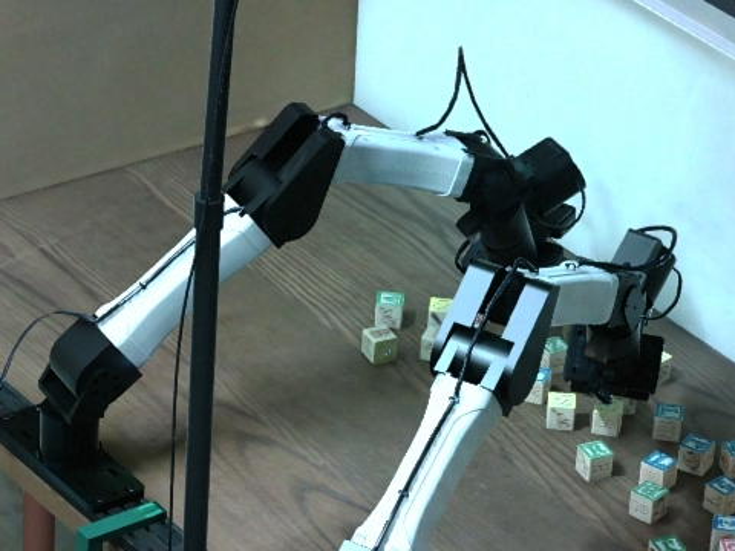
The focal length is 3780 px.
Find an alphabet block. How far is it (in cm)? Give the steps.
Location: (694, 449)
Edge pixels: (690, 472), (701, 437)
Size in the image = sqrt((701 - 690)**2 + (472 - 437)**2) = 37 px
Physical size ~ 4.0 cm
Depth = focal length * physical size / size in the image = 3780 * 4.0 / 37 = 408.6 cm
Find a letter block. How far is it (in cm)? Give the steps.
Location: (643, 499)
Edge pixels: (645, 521), (651, 482)
Size in the image = sqrt((651 - 645)**2 + (521 - 482)**2) = 39 px
Physical size ~ 4.3 cm
Depth = focal length * physical size / size in the image = 3780 * 4.3 / 39 = 416.8 cm
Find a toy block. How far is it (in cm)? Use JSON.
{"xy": [720, 501], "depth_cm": 403.6}
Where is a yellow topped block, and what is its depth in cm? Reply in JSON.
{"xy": [608, 417], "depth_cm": 415.8}
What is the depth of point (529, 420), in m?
4.19
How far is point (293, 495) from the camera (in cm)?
402.3
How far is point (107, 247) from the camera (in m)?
4.45
